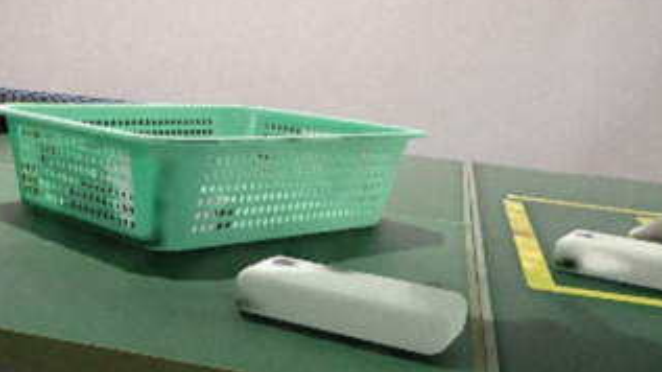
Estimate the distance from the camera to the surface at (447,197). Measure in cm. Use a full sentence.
Looking through the camera, the surface at (447,197) is about 130.5 centimetres away.
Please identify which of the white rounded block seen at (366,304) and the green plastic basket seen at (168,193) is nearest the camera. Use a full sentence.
Comparing how far the white rounded block seen at (366,304) and the green plastic basket seen at (168,193) are from the camera, the nearer is the white rounded block.
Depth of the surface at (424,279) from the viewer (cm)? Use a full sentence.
Measured from the camera, the surface at (424,279) is 83.3 centimetres away.
